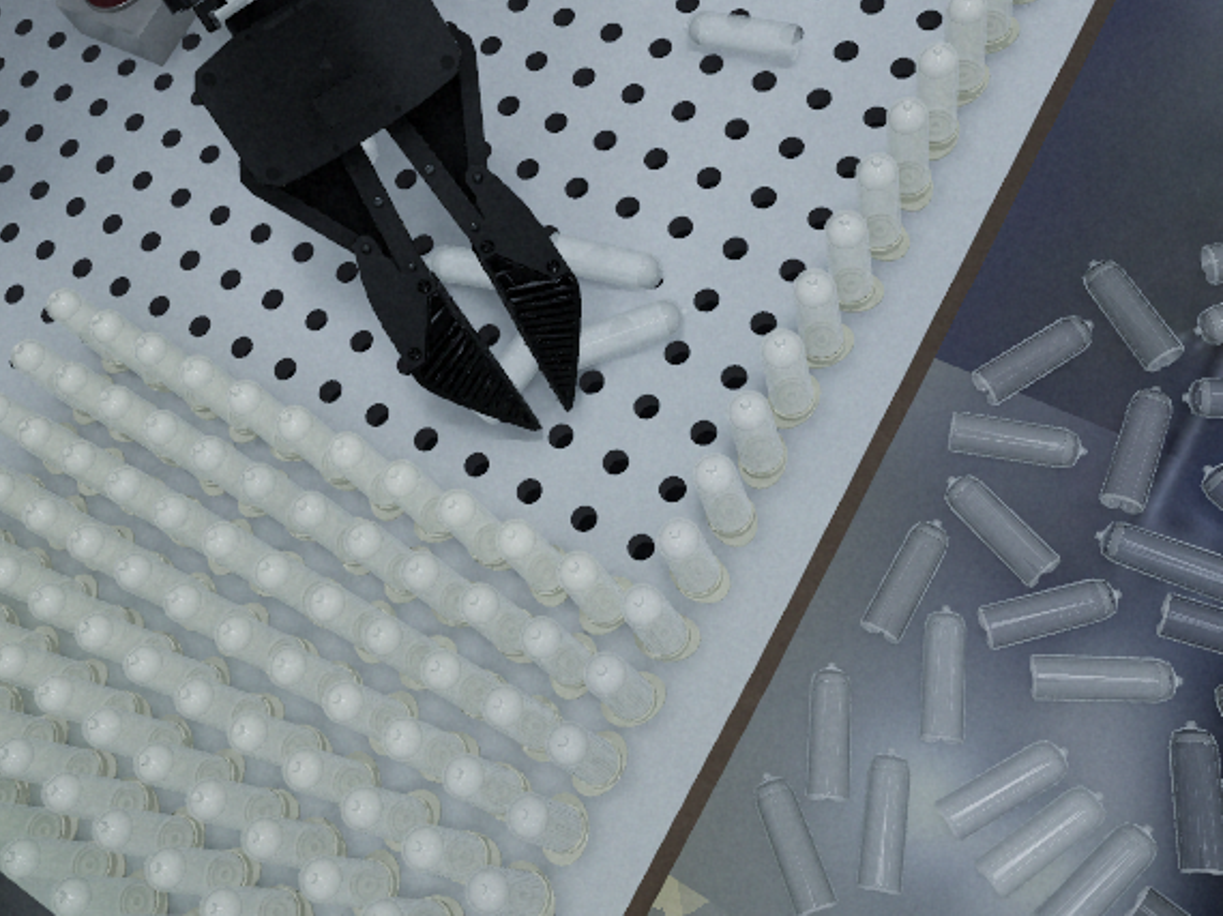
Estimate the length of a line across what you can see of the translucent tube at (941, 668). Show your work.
Physical size ≈ 4.5 cm
Opposite edges: (941, 611), (941, 737)
Size in the image = 737 - 611 = 126 px
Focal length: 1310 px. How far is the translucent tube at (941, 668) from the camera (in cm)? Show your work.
Distance from the camera = focal length × physical size / size in the image = 1310 × 4.5 / 126 = 46.8 cm
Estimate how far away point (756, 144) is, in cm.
52.4
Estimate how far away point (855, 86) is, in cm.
52.2
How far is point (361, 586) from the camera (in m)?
0.496
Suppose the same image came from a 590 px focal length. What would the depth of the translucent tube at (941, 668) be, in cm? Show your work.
Distance from the camera = focal length × physical size / size in the image = 590 × 4.5 / 126 = 21.1 cm
